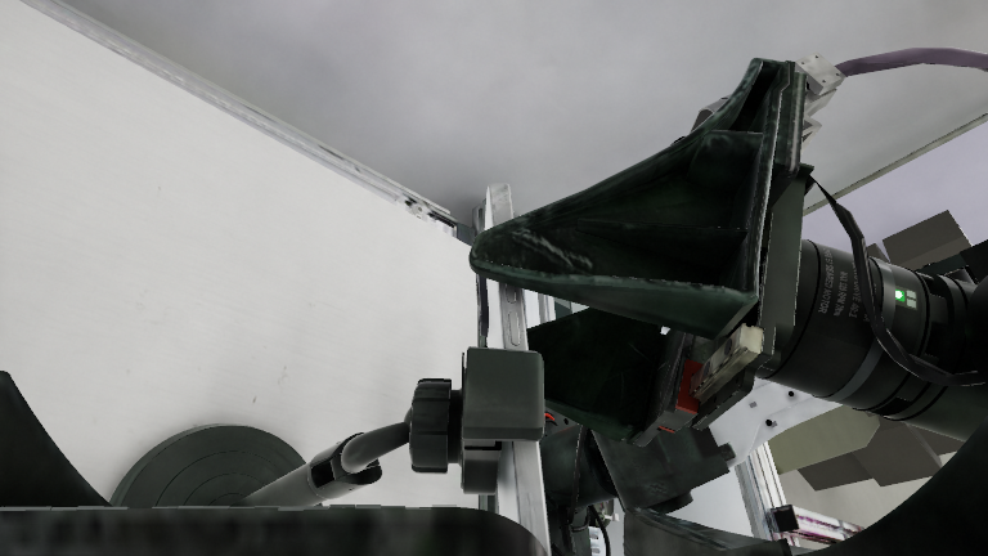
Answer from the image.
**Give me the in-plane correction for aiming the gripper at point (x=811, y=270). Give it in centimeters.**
Just 11 centimeters to the right and 2 centimeters up.

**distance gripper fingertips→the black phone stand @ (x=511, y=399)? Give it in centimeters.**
2 centimeters away.

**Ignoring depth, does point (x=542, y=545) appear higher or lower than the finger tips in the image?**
Point (x=542, y=545) is lower in the image.

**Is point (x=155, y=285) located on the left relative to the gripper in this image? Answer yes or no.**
yes

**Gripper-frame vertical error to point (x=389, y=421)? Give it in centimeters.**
For the arm to point straight at point (x=389, y=421), its up/down shift in the gripper frame is 18 centimeters down.

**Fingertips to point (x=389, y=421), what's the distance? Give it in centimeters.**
About 29 centimeters straight-line.

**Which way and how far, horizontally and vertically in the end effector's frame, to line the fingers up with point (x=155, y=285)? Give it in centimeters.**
Aligning the claw with point (x=155, y=285) in gripper coordinates takes 21 centimeters to the left and 6 centimeters down.

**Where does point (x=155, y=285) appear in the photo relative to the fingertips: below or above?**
In the photo, point (x=155, y=285) is above the fingertips.

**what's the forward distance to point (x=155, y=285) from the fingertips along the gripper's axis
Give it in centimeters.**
About 20 centimeters, forward only.

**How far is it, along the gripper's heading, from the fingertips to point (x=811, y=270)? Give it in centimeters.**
8 centimeters in the pointing direction.

